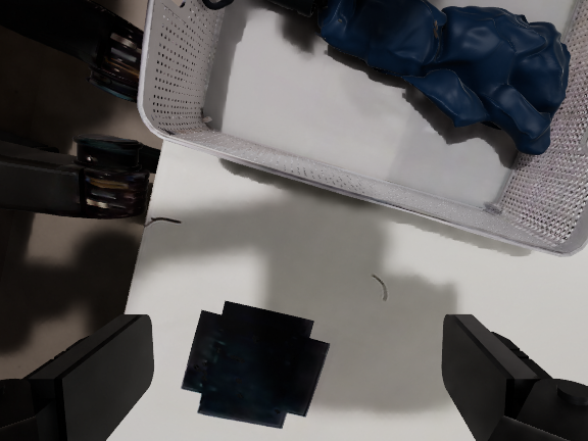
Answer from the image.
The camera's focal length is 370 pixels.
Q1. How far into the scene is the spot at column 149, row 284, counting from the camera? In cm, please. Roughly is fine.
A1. 41

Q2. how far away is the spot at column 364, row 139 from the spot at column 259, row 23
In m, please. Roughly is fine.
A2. 0.15

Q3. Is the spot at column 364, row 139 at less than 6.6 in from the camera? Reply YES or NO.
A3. NO

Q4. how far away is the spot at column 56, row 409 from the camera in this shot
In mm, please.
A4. 76

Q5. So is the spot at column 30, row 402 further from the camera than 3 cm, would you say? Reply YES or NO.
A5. YES

